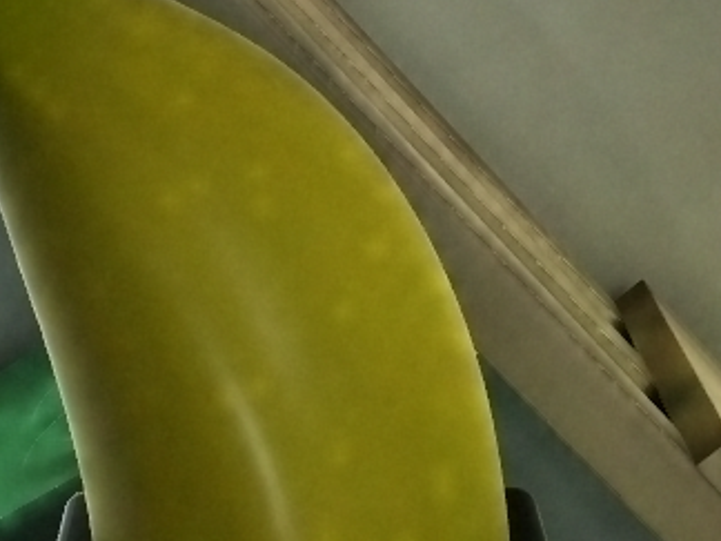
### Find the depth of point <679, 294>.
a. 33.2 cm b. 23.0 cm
b. 23.0 cm

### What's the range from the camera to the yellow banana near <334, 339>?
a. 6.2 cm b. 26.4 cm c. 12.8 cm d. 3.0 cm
c. 12.8 cm

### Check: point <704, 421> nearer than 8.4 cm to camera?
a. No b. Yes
a. No

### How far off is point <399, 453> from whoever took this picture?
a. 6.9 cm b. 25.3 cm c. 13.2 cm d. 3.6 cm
c. 13.2 cm

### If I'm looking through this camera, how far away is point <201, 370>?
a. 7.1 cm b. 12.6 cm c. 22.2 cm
b. 12.6 cm

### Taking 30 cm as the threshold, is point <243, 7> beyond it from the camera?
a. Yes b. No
b. No

